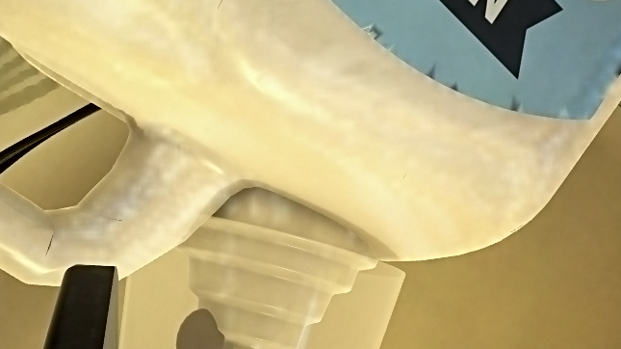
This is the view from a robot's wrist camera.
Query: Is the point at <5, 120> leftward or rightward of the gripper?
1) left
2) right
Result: 1
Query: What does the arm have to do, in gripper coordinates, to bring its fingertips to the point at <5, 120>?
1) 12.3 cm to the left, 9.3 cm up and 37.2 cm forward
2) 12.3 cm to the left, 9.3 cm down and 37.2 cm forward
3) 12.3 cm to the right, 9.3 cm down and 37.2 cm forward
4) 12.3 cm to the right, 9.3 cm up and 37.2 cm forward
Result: 2
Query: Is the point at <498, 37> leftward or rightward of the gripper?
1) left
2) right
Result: 2
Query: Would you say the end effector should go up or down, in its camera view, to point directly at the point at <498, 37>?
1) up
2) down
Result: 1
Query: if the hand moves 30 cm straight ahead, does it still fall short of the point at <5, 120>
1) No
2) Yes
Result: 2
